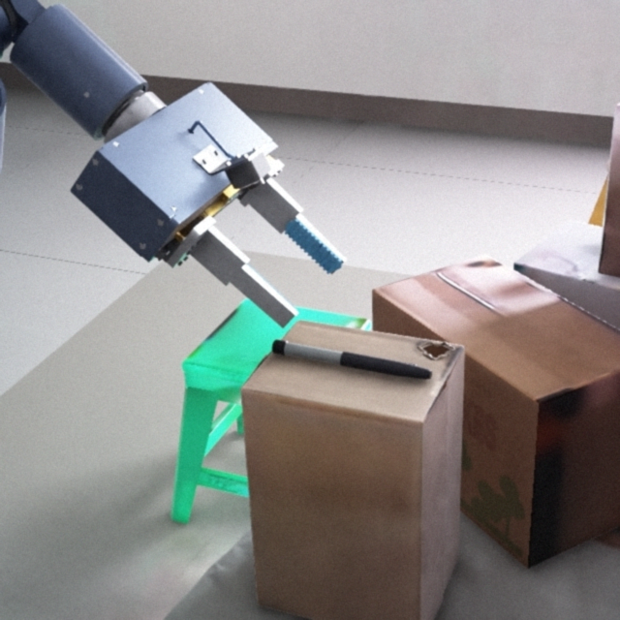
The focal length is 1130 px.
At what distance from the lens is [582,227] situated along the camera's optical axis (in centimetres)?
116.0

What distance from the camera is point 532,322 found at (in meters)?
0.980

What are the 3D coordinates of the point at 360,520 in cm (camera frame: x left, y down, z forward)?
(-3.8, 15.5, 83.5)

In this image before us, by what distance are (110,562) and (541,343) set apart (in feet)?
3.307

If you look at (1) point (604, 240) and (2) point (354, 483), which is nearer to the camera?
(2) point (354, 483)

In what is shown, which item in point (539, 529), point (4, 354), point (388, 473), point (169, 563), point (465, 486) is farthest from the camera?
point (4, 354)

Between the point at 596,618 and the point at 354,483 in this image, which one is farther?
the point at 596,618

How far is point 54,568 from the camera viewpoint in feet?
5.701

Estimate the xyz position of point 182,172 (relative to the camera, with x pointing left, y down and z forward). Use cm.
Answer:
(8.8, -9.5, 78.6)

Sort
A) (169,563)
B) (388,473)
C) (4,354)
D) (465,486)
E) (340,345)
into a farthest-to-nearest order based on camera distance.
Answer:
(4,354) > (169,563) > (465,486) > (340,345) > (388,473)

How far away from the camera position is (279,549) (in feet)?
2.889

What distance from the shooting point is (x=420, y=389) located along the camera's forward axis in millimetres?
811

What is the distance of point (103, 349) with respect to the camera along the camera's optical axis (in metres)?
2.332

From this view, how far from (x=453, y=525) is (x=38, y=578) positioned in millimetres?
982

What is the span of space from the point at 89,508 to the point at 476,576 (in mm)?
1056

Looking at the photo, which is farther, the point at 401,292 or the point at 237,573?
the point at 401,292

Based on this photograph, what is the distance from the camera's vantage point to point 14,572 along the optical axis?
1733 mm

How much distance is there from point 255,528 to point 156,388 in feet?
4.369

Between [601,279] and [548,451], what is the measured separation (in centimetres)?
22.5

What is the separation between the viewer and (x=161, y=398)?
2.155 metres

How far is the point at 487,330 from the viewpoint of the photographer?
38.17 inches

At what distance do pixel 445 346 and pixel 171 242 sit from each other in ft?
0.755

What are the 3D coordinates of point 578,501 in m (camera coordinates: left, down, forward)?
(-0.224, 0.159, 0.944)
